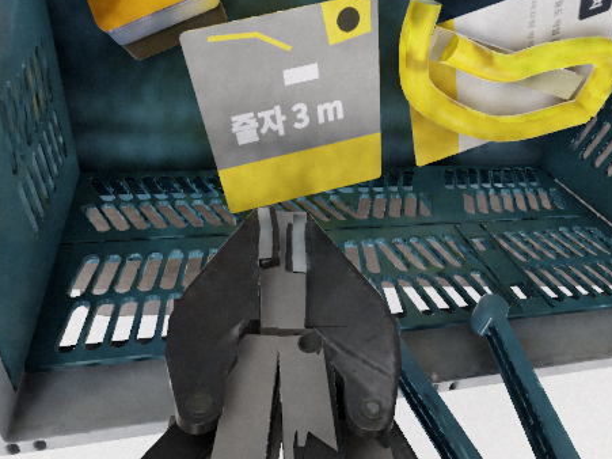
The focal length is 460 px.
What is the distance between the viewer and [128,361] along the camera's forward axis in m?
0.153

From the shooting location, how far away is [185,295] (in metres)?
0.090

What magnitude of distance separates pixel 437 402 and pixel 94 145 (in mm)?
196

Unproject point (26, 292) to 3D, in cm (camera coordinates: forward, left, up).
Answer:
(14.7, 9.1, -2.0)

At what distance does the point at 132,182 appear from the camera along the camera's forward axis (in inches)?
9.53

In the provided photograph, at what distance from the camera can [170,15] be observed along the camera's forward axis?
0.175m

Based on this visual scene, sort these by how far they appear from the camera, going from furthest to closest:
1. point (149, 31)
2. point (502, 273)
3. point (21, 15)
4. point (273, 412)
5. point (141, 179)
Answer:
point (141, 179) → point (502, 273) → point (149, 31) → point (21, 15) → point (273, 412)

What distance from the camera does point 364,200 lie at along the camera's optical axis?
0.303 metres

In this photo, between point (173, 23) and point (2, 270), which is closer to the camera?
point (2, 270)

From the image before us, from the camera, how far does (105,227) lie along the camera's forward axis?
0.883 ft

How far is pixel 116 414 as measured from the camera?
0.138 meters

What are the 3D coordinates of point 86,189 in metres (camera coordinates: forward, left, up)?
(0.223, 0.109, 0.020)

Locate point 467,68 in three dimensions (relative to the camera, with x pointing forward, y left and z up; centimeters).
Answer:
(20.4, -7.2, 7.2)

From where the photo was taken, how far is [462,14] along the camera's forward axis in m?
0.204

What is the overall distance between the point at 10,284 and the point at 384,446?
118 millimetres

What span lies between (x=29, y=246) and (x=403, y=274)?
145 millimetres

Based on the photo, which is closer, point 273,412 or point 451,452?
point 273,412

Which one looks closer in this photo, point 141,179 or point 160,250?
point 160,250

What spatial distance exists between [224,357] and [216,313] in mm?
10

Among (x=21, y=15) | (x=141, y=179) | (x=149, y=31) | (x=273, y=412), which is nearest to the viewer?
(x=273, y=412)

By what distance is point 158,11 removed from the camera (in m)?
0.170

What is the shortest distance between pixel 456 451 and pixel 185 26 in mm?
183

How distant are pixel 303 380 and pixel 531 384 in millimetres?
101
